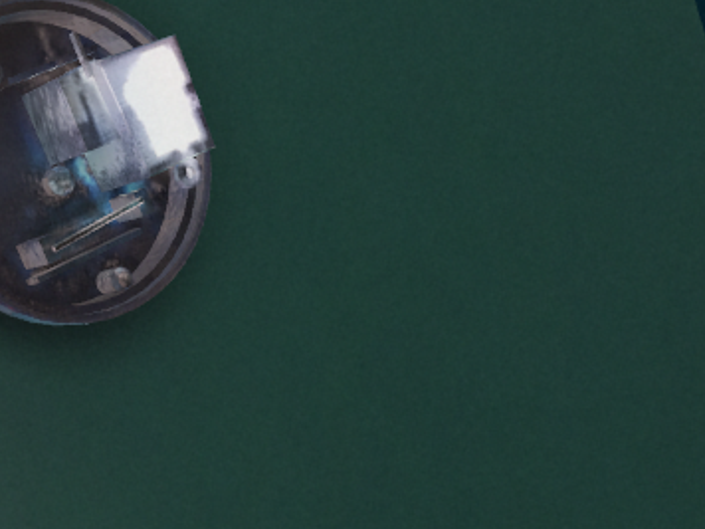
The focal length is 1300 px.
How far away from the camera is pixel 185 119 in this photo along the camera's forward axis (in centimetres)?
25.2

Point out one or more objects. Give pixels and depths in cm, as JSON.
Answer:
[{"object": "dark housing", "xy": [62, 161], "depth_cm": 25.1}]

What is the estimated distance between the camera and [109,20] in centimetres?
25.9

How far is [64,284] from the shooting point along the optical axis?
255mm

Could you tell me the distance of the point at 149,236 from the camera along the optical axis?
268 millimetres

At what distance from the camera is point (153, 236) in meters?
0.268
